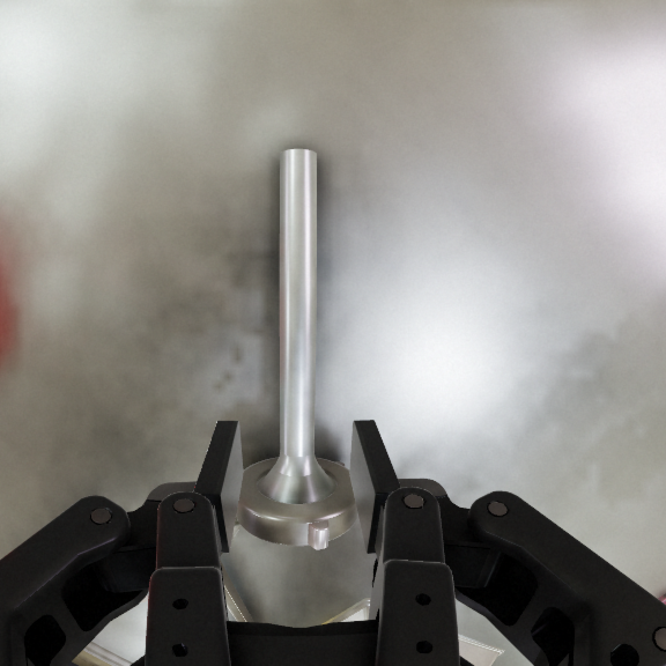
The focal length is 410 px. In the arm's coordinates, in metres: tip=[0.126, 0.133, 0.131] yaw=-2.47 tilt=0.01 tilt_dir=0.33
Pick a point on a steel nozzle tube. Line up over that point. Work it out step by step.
Steel nozzle tube: at (295, 232)
Going straight down, the gripper lands at: (296, 373)
Gap right in the image ≈ 0.000 m
Gap up in the image ≈ 0.063 m
Image right, in the arm's axes = (cos(yaw), sin(yaw)) = (cos(-2.47), sin(-2.47)) = (-0.783, -0.622)
Image up, in the arm's axes = (-sin(yaw), cos(yaw)) = (0.622, -0.783)
Move = gap right × image right + gap up × image up = 0.000 × (-0.783, -0.622) + 0.063 × (0.622, -0.783) = (0.039, -0.049) m
New position = tip + move = (0.126, 0.133) + (0.039, -0.049) = (0.165, 0.084) m
Distance to move = √(0.039² + (-0.049)²) = 0.063 m
Already lined up (within 0.02 m)? 0.063 ≥ 0.02, so no
